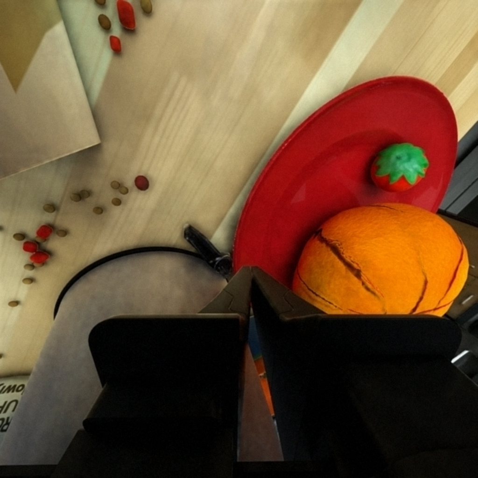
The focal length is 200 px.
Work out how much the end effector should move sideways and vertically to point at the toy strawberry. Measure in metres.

Shift it 0.13 metres to the right and 0.06 metres up.

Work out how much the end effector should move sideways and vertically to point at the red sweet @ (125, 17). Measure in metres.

Shift it 0.06 metres to the left and 0.12 metres up.

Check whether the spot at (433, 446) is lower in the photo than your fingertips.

Yes.

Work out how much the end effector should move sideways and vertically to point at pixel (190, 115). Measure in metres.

Shift it 0.04 metres to the left and 0.09 metres up.

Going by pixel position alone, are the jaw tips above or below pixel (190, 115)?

In the image, the jaw tips are below pixel (190, 115).

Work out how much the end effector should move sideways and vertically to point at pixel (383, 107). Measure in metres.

Shift it 0.11 metres to the right and 0.10 metres up.

